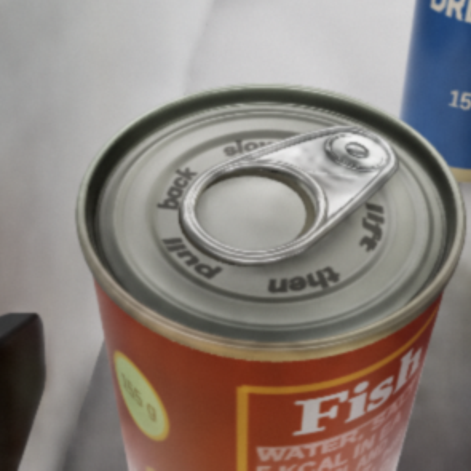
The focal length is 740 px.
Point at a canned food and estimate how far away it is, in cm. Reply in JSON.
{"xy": [284, 264], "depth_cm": 10.0}
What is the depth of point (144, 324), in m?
0.089
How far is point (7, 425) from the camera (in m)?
0.084
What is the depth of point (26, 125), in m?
0.133
